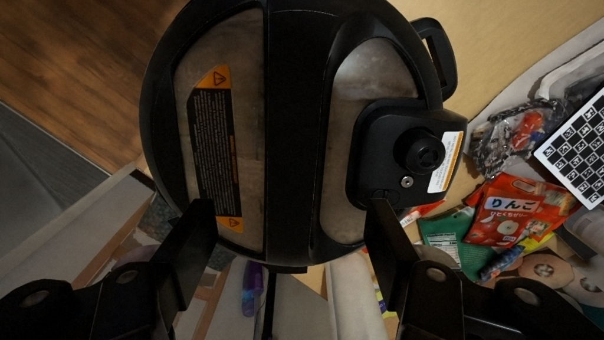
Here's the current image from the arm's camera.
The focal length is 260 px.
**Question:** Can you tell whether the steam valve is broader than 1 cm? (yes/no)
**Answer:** yes

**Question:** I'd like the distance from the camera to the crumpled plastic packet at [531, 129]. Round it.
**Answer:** 45 cm

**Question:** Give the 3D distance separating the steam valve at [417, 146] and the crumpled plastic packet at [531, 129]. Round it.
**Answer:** 42 cm

